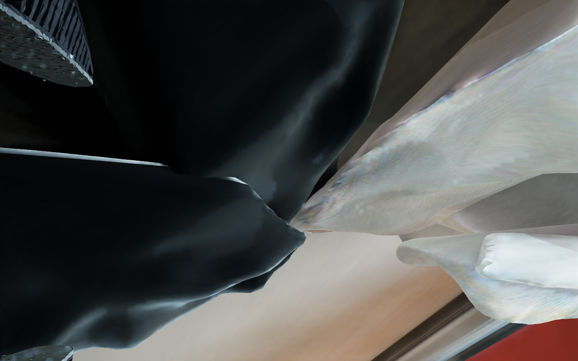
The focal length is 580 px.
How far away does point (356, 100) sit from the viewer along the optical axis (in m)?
0.28

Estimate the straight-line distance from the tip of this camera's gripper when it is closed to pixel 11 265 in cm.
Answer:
3.5

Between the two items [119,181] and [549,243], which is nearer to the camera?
[119,181]

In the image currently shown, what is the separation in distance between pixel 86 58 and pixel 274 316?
580 millimetres

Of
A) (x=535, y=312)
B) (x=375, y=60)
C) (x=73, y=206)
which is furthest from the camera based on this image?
(x=535, y=312)

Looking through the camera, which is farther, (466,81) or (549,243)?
(549,243)

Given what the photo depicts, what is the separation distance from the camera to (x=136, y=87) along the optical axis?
21.0 cm

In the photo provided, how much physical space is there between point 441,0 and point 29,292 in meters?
0.24

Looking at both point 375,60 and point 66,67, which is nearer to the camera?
point 66,67

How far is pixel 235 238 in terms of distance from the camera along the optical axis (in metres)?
0.27

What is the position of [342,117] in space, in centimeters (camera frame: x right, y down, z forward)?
(2.6, -3.0, 27.8)

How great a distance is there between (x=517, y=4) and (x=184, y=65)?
7.36 inches

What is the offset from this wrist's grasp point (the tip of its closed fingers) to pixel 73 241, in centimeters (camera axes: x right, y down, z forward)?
(-0.8, 1.0, 0.8)

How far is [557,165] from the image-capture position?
277 millimetres

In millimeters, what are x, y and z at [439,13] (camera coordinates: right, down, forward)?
(82, -92, 318)

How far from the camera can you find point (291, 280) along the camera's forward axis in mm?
622

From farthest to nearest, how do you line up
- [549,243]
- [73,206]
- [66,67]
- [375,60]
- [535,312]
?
[535,312]
[549,243]
[375,60]
[73,206]
[66,67]

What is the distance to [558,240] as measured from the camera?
311 mm

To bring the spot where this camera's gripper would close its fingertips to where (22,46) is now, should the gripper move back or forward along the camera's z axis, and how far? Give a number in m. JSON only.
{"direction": "back", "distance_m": 0.049}

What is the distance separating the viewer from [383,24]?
0.26 meters

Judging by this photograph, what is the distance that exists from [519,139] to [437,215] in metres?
0.12

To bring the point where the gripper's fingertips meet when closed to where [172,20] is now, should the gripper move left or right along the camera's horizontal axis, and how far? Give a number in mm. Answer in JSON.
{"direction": "right", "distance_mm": 27}

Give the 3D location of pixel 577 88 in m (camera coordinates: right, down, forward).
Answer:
(0.119, -0.038, 0.238)

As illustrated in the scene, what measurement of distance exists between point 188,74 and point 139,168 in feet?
0.12

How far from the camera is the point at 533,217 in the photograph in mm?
358

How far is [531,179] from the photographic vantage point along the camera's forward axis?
1.082ft

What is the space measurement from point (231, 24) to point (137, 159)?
66 millimetres
